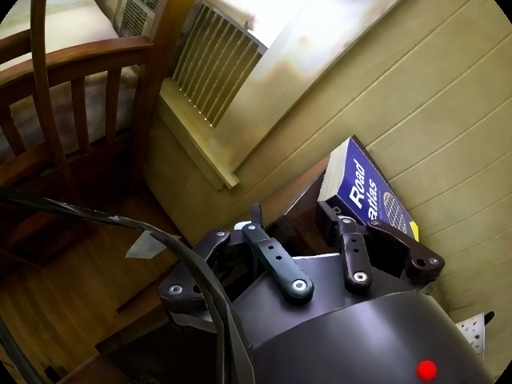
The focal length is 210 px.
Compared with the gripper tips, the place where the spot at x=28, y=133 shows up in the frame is higher.
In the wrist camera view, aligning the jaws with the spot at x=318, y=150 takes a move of 11.5 cm right and 1.6 cm up.
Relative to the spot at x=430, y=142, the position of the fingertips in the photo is lower.
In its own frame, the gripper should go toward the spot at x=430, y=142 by 28.8 cm right and 6.4 cm up.
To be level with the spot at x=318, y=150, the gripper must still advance 27.7 cm.
